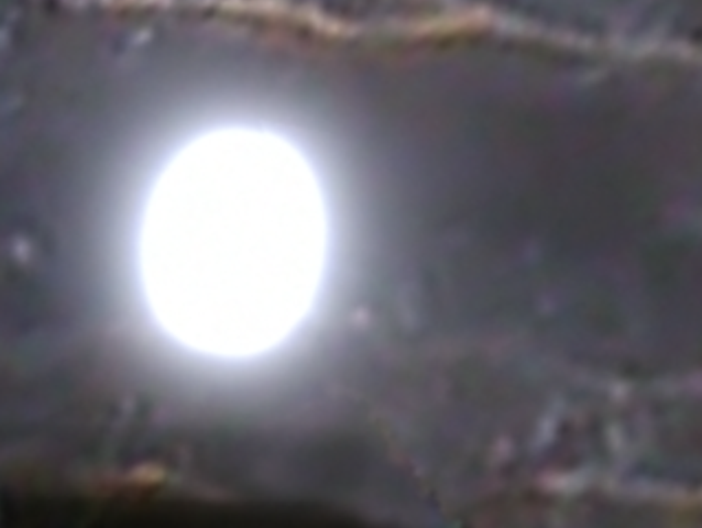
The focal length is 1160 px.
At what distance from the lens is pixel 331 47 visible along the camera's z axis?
9.68 inches

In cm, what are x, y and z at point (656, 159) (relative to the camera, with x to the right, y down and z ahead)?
(6.3, -2.2, 25.3)

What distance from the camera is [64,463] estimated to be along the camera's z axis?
0.757 ft

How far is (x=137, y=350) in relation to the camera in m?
0.235

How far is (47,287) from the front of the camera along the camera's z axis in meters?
0.233

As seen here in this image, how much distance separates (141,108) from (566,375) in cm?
10.3

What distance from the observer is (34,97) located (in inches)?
9.29

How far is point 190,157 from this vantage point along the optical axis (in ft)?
0.786

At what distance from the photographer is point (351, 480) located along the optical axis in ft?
0.782

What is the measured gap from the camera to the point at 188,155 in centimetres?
24.0

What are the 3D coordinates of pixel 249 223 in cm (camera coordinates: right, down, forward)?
(-2.1, -0.8, 24.0)

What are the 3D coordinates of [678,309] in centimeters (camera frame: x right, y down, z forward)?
(6.7, 0.9, 25.1)

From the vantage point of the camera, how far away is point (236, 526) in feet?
0.769

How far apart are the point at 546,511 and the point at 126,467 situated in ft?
0.279
